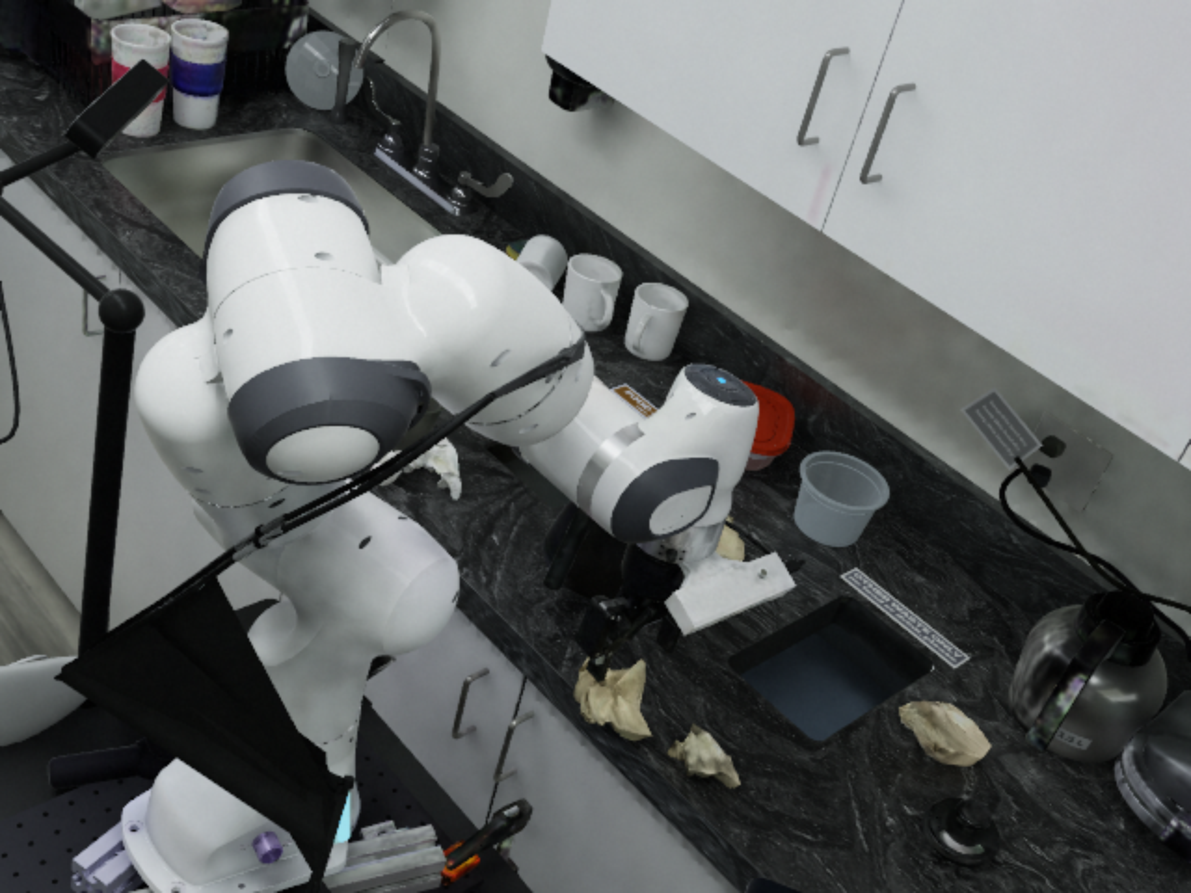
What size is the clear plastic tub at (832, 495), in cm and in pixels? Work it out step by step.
Actual span ~ 10.8 cm
Opposite edges: (798, 494), (883, 505)
Apparent span = sqrt((883 - 798)**2 + (505 - 494)**2) = 86 px
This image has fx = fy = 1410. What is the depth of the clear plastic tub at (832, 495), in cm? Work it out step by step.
Depth = focal length * actual span / apparent span = 1410 * 10.8 / 86 = 177.1 cm
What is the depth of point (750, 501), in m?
1.841
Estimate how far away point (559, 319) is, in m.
0.956
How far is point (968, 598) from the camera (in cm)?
177.8
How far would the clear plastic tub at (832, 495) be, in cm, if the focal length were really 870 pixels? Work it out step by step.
Depth = focal length * actual span / apparent span = 870 * 10.8 / 86 = 109.3 cm
